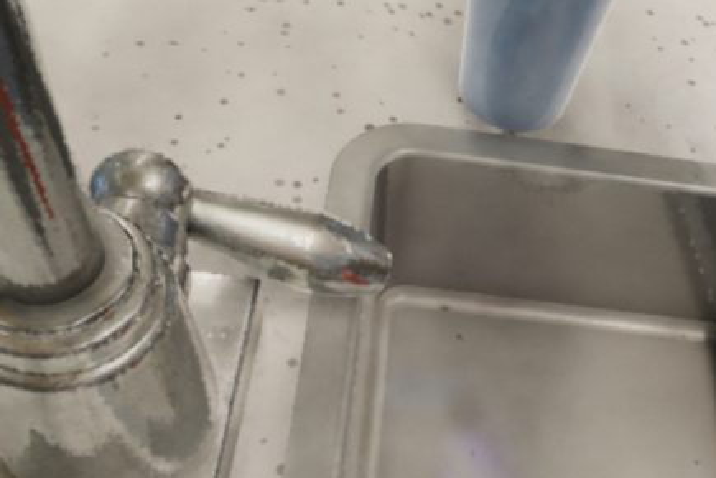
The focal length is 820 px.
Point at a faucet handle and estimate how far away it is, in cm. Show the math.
Pixel: (348, 267)
Endpoints: (89, 176), (386, 284)
Size in pixels = √((386 - 89)² + (284 - 176)²) = 316 px
Actual size ≈ 7.5 cm
Depth = focal length · actual size / size in pixels = 820 · 7.5 / 316 = 19.5 cm
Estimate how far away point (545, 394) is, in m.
0.304
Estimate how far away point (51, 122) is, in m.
0.109
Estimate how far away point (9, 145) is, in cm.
10.5
